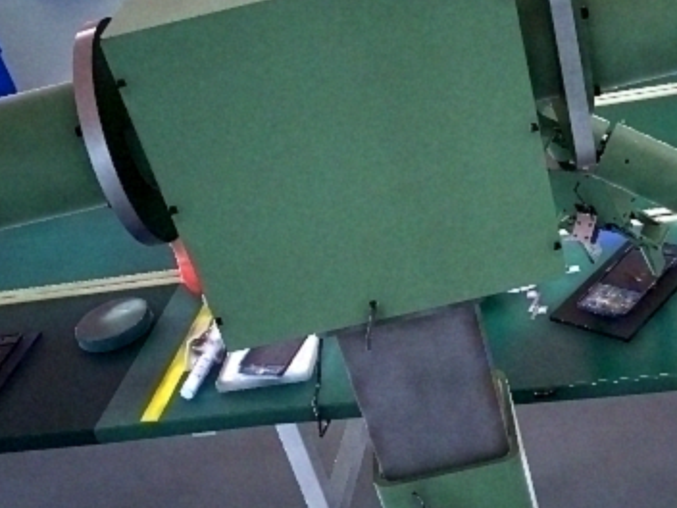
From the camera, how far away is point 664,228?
1.249 meters

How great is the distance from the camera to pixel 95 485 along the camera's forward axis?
2.578 m

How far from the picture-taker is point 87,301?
5.733 feet

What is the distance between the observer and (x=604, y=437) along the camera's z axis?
2.209m

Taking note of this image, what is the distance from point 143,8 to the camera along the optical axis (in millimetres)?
819

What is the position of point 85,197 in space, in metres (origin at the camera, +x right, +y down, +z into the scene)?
(-0.204, -0.046, 0.887)

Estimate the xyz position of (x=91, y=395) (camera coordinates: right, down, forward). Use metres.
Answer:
(-0.340, 0.197, 1.505)

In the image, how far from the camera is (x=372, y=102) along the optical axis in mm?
792

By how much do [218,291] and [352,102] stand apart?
0.659ft

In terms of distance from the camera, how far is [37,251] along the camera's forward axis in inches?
77.42

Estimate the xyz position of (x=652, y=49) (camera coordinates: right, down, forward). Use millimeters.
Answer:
(245, -160, 800)

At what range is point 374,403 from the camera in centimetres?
96.8

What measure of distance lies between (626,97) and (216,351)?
881mm

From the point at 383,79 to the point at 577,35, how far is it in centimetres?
15.1

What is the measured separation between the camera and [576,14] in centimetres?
77.9

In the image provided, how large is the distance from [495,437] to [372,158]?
32.6 cm
